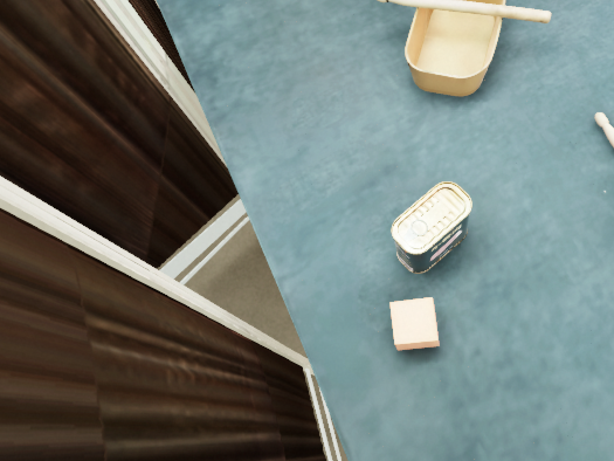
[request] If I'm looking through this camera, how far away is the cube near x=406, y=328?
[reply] 65.9 centimeters
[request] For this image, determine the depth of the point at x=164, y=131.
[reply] 105.9 centimeters
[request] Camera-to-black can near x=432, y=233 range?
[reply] 65.2 centimeters
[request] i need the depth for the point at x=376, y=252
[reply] 74.8 centimeters
